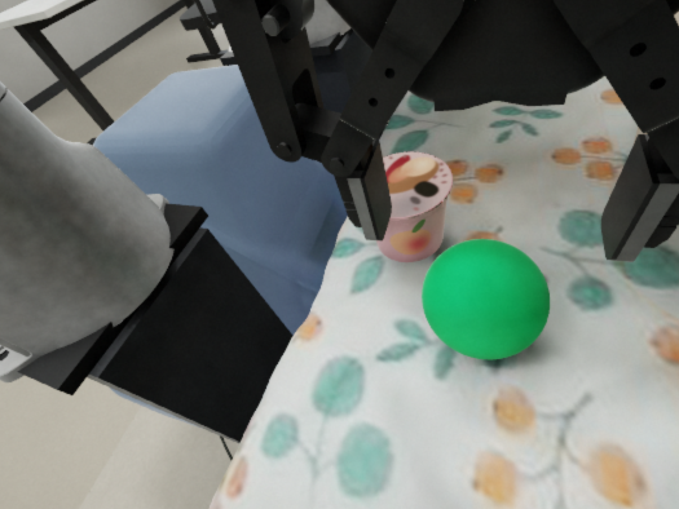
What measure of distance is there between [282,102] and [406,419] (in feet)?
0.518

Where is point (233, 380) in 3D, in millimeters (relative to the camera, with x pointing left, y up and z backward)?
(114, -136, -383)

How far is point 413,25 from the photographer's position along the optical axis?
70 mm

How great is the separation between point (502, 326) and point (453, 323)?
20 millimetres

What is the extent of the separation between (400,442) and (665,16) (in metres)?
0.178

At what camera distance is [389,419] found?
7.09 inches

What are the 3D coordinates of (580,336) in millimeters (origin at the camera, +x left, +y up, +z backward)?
(-127, -43, -180)

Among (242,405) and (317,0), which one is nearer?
(242,405)

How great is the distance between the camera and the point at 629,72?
0.067 metres

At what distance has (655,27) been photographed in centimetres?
6.1

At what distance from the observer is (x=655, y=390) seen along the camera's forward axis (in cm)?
15.8

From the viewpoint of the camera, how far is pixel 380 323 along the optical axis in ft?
0.704

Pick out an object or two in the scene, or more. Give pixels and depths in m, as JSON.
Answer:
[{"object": "green round ball", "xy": [471, 292], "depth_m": 0.151}]

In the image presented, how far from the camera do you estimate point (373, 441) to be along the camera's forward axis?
0.577ft

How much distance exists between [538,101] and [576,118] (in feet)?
0.863

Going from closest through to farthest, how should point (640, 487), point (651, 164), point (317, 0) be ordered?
point (651, 164) → point (640, 487) → point (317, 0)

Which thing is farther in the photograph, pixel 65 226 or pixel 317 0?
pixel 317 0

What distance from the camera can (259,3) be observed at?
86 mm
